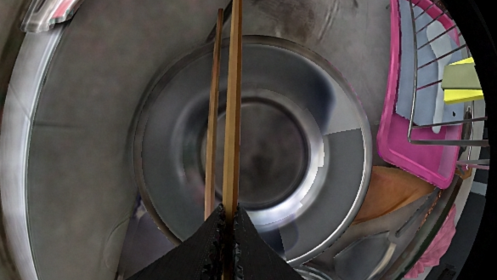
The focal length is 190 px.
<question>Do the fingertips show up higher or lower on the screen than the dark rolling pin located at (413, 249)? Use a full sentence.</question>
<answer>In the 2D image, the fingertips appear higher than the dark rolling pin located at (413, 249).</answer>
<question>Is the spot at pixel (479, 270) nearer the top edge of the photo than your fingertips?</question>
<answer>No.</answer>
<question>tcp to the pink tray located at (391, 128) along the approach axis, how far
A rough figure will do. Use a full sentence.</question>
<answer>Only counting the approach direction, the pink tray located at (391, 128) is forward of the fingertip plane by 9 centimetres.</answer>
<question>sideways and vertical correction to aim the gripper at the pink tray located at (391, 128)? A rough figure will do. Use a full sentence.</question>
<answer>The sideways and vertical offset from the gripper's axis to the pink tray located at (391, 128) is 17 centimetres right and 2 centimetres up.</answer>
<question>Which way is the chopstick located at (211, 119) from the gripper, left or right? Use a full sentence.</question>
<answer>The chopstick located at (211, 119) is positioned to the gripper's left.</answer>
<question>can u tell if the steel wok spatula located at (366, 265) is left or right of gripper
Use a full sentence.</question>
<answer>Horizontally, the steel wok spatula located at (366, 265) is offset from the gripper to the right.</answer>
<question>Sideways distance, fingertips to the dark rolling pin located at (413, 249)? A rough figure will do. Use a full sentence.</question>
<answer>The TCP must translate sideways to align with the dark rolling pin located at (413, 249), by 24 centimetres right.</answer>
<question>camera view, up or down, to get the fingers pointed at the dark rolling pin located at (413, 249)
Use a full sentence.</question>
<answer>In image space, the end effector points at the dark rolling pin located at (413, 249) after moving down.</answer>
